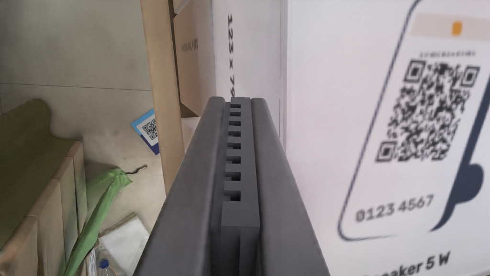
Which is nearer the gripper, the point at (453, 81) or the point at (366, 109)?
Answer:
The point at (366, 109), it's closer.
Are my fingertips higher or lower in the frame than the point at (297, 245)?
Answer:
In the frame, the fingertips appear higher than the point at (297, 245).
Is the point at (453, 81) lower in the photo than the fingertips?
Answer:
No.
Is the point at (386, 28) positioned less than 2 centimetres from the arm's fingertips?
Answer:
No.
